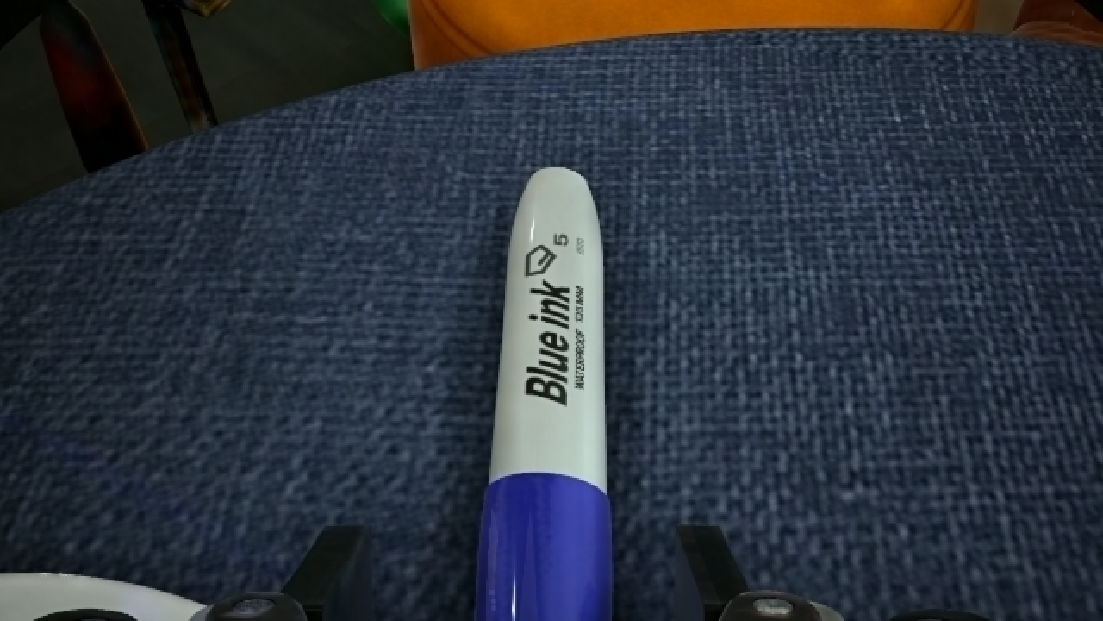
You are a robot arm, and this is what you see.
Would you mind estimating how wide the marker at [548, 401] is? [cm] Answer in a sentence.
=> The marker at [548, 401] is approximately 2.0 centimetres in width.
